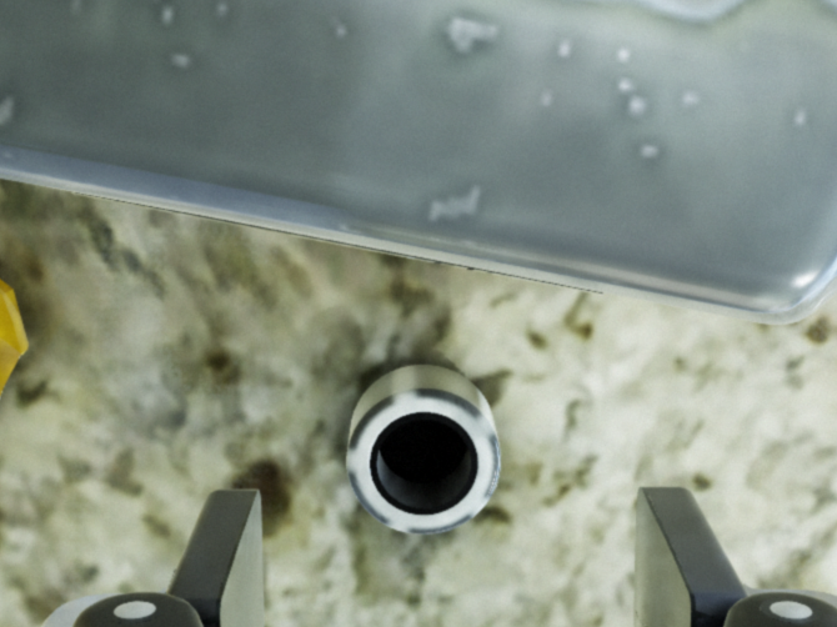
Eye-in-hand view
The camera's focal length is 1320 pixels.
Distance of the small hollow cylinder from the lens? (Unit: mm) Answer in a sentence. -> From the viewpoint of this photo, the small hollow cylinder is 208 mm away.
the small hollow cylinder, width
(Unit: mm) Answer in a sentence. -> The estimated width of the small hollow cylinder is 23 mm.
